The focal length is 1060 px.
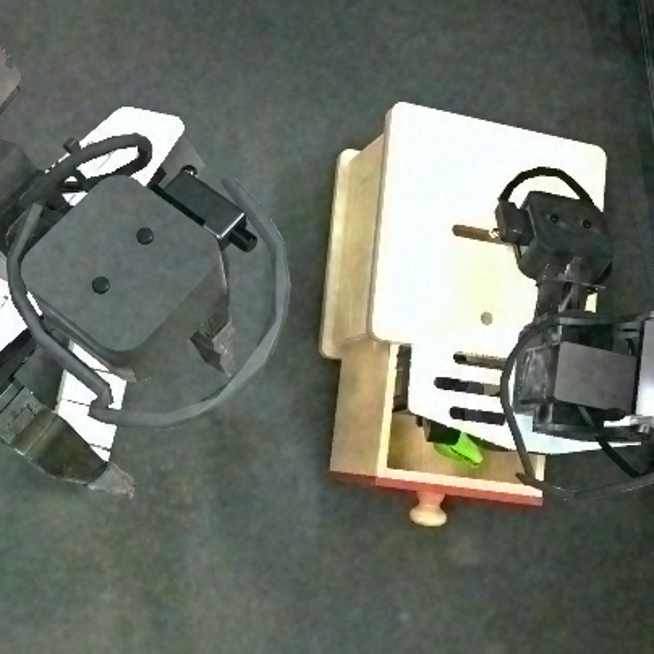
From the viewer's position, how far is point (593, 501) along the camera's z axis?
0.796m

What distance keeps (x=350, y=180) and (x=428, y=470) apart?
210mm

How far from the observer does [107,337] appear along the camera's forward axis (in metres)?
0.299

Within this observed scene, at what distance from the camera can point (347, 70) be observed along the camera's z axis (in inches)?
30.52

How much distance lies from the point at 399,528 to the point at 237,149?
0.288 m

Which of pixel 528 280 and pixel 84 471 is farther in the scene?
pixel 528 280

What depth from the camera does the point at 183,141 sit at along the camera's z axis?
1.342 ft

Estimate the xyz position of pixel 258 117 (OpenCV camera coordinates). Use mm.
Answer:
(-48, -147, 747)

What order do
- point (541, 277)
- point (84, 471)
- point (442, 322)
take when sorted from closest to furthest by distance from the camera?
point (84, 471)
point (541, 277)
point (442, 322)

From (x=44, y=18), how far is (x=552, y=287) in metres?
0.382

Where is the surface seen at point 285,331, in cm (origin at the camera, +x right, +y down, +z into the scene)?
(-2.9, 0.3, 73.3)

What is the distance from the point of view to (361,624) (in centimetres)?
72.2

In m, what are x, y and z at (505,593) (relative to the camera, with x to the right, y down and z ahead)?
(0.129, 0.192, 0.762)

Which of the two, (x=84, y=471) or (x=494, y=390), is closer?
(x=84, y=471)

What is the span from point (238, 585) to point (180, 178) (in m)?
0.433

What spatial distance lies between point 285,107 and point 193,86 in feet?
0.220

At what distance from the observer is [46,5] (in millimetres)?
707

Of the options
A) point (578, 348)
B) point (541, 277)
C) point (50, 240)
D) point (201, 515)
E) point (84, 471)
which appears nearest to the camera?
point (50, 240)

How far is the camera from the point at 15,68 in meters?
0.347

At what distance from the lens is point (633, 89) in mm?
858

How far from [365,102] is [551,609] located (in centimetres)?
39.3

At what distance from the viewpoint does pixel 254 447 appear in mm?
714

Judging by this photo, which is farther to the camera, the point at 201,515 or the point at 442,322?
the point at 201,515
